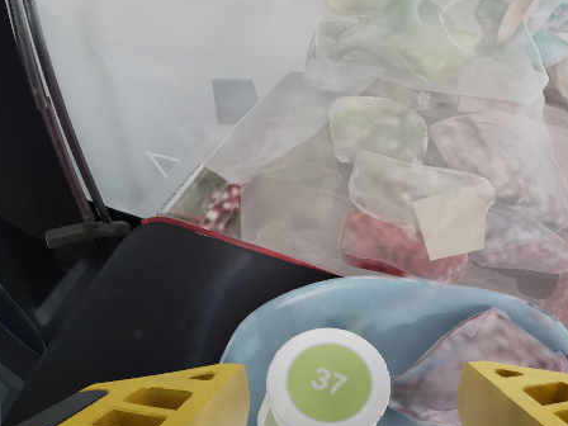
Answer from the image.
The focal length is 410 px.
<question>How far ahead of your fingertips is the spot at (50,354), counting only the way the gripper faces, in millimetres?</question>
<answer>About 41 millimetres, forward only.</answer>
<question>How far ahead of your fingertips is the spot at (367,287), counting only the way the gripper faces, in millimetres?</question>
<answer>About 58 millimetres, forward only.</answer>
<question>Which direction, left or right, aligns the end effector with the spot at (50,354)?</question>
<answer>Going by the photo, left.</answer>
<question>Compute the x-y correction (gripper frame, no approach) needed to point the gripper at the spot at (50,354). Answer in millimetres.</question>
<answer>Go 132 millimetres to the left and 36 millimetres down.</answer>
